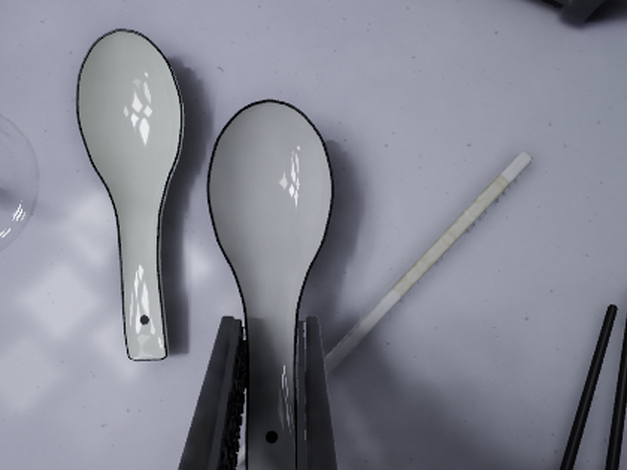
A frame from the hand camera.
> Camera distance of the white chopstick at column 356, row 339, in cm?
16.5 centimeters
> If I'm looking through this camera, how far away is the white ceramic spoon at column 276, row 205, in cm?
15.5 centimeters
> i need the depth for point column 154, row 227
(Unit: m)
0.165 meters
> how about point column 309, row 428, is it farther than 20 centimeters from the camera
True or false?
false
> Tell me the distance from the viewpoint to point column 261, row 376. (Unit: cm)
13.3 centimeters
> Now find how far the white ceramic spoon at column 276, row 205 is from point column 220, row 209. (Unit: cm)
2.1 centimeters
